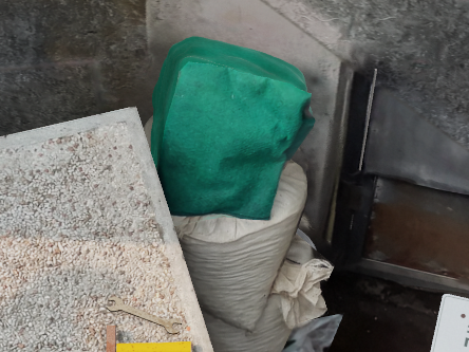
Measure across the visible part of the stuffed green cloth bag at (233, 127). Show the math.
Physical size: about 34.2 cm
Edge pixels: (233, 44), (233, 217)
Size in pixels = 217 - 44 = 173 px
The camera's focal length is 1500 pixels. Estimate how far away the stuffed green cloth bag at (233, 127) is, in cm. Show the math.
Distance = focal length * physical size / size in pixels = 1500 * 34.2 / 173 = 296.5 cm
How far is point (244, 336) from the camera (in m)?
3.06
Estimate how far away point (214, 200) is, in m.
2.89
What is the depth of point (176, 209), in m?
2.86
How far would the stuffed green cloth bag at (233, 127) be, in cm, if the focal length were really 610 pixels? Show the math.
Distance = focal length * physical size / size in pixels = 610 * 34.2 / 173 = 120.6 cm
